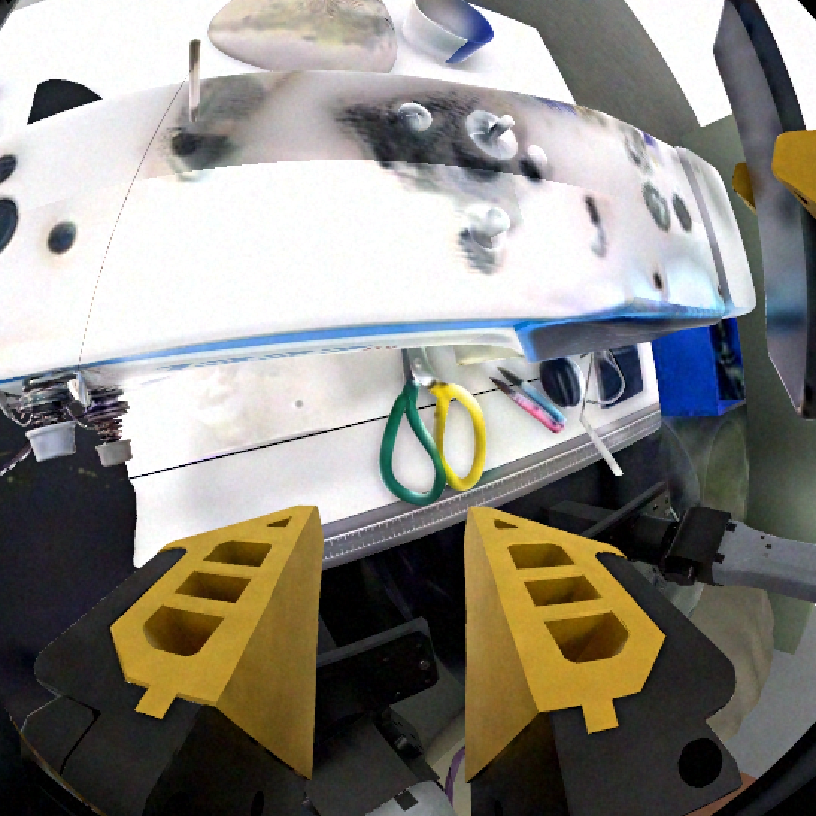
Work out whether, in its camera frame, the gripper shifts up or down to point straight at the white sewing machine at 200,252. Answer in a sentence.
From the wrist cam's viewpoint, getting the tool on the white sewing machine at 200,252 means going up.
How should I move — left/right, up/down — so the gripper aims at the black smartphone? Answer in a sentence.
To line the gripper up with the black smartphone, it should move 5.8 in right and 2.9 in up.
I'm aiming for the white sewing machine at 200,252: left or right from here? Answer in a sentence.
With the gripper as reference, the white sewing machine at 200,252 sits to the left.
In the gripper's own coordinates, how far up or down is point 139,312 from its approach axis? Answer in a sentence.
To line the gripper up with point 139,312 in its own frame, it must move 1.9 in up.
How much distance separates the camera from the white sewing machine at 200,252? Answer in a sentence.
Measured from the camera, the white sewing machine at 200,252 is 3.3 in away.
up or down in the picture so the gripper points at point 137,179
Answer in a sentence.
To aim directly at point 137,179, the end effector must shift, in its own camera frame, up.
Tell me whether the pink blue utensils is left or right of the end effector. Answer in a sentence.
From the hand's current position, the pink blue utensils is to the right.
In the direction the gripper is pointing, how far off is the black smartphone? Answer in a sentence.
The remaining forward travel before the fingers are even with the black smartphone is 1.7 in.
